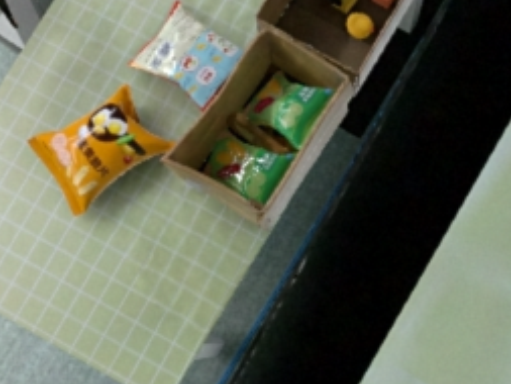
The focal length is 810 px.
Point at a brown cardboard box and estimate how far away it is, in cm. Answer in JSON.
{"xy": [257, 63], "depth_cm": 145.0}
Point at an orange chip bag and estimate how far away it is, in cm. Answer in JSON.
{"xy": [79, 164], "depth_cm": 143.7}
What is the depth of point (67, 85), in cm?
155.1
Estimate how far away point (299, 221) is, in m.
2.21
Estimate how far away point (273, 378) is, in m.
2.14
